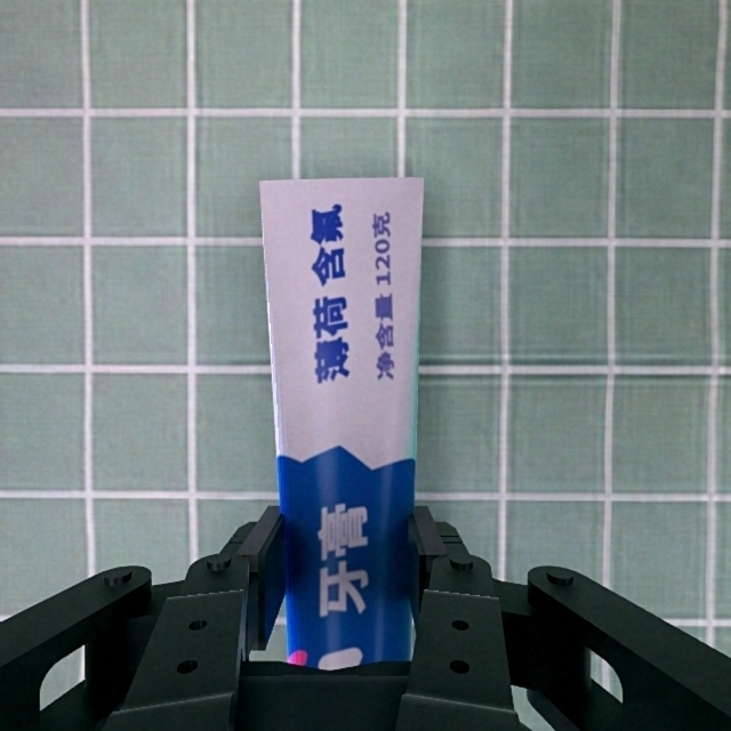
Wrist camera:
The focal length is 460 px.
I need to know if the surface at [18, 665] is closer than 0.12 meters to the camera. yep
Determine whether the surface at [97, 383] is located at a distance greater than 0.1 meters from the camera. yep
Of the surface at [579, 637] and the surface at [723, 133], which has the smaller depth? The surface at [579, 637] is nearer.
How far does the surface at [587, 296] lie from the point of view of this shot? It's 0.168 meters away.
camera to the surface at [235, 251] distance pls 0.168 meters or so.
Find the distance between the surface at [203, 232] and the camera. Close to 0.168 meters.
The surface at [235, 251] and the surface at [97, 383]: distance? roughly 0.071 meters
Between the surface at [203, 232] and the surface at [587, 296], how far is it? Straight line: 0.144 meters.
